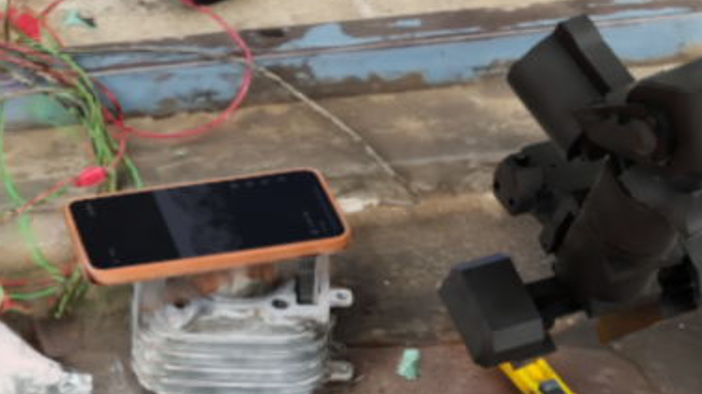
Are the camera and the phone located at (304, 216) separated by more than 1 meter? (Y/N)
Y

Give the depth of the spot at (606, 75) relative to the camera.
1.50 meters

Depth reading at the spot at (60, 385)?
1.68 meters

